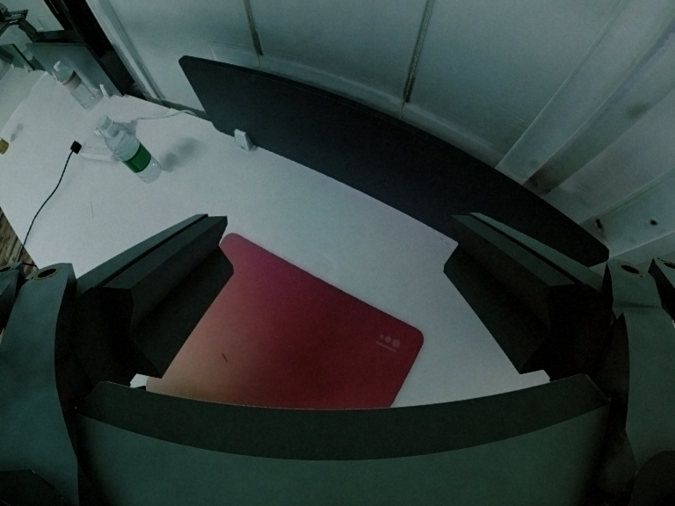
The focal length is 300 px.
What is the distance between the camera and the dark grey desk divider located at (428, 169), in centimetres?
Roughly 41.8 centimetres from the viewpoint.
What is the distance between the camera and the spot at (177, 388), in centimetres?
Roughly 50.2 centimetres from the viewpoint.
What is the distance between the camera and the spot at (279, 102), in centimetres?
Roughly 43.7 centimetres from the viewpoint.
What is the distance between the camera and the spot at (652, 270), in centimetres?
Roughly 3.9 centimetres from the viewpoint.
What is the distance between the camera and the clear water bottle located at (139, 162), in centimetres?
Roughly 54.2 centimetres from the viewpoint.
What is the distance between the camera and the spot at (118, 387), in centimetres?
Roughly 2.2 centimetres from the viewpoint.
